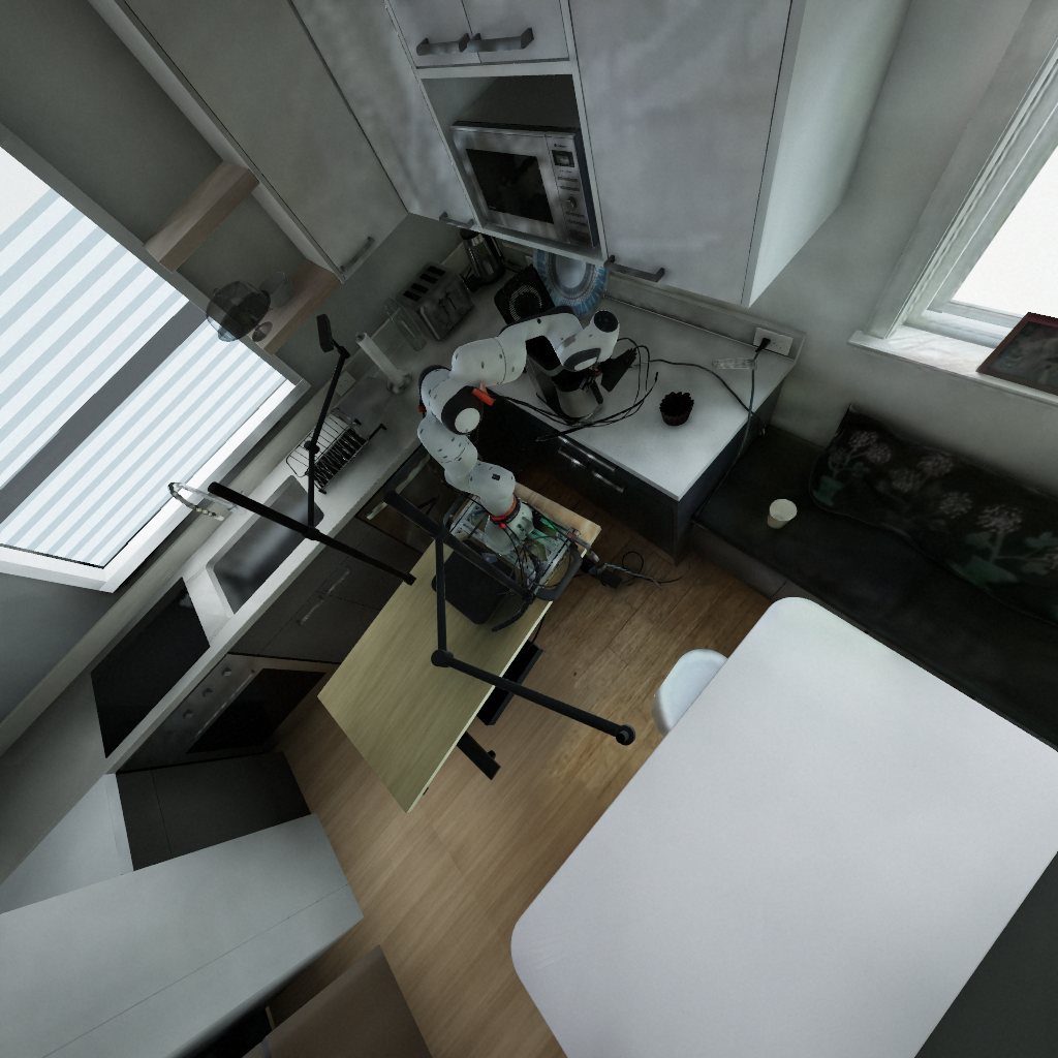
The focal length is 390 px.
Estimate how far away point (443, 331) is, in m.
2.02
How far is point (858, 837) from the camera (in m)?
1.01
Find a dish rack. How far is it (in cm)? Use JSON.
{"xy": [341, 458], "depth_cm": 192.0}
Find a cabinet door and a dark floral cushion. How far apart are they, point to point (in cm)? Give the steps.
Cabinet door: at (255, 90), depth ≈ 119.1 cm
Dark floral cushion: at (1002, 550), depth ≈ 114.7 cm
Gap in the image plane ≈ 260.9 cm
Depth gap = 119.1 − 114.7 = 4.4 cm
Straight-line distance = √(gap in the image plane² + depth gap²) = √(260.9² + 4.4²) = 260.9 cm
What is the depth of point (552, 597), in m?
1.42
